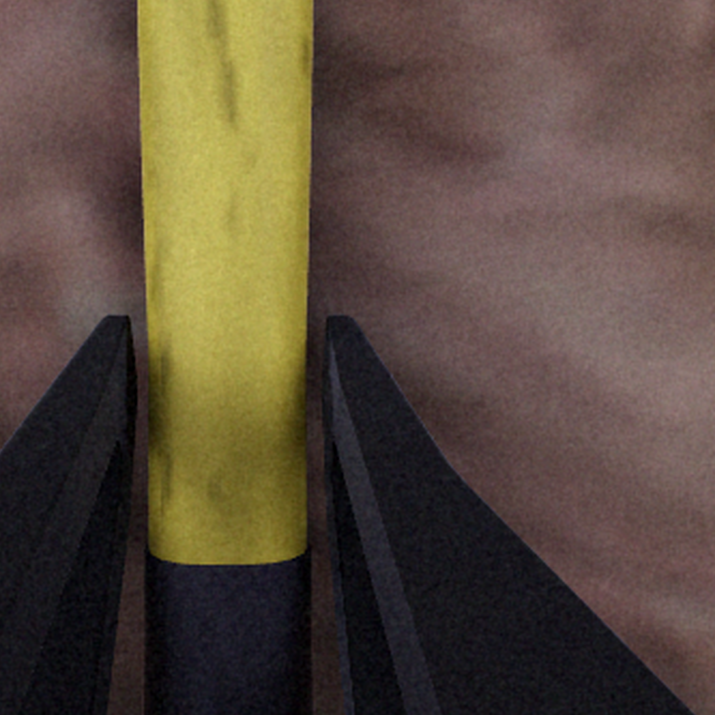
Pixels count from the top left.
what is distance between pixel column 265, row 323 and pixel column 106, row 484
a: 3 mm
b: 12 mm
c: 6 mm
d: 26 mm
d
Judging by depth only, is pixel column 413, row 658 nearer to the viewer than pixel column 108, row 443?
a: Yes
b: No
a
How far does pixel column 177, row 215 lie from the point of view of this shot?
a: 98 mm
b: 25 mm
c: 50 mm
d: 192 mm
a
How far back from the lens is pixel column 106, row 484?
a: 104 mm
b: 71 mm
a
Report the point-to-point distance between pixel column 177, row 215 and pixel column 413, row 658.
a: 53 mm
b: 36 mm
a
